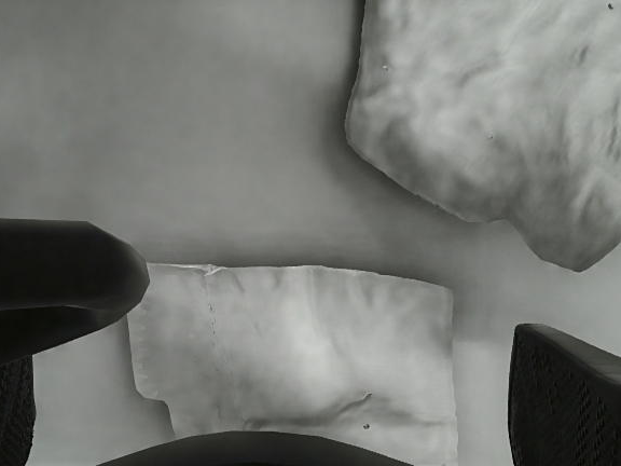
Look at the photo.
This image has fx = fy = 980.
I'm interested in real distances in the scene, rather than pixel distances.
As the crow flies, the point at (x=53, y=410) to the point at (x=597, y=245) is 132 mm.
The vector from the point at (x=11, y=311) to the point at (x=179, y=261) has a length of 124 mm.
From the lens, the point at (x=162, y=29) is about 167 mm away.
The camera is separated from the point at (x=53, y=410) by 222 mm.
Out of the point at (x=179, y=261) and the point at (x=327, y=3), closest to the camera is the point at (x=327, y=3).
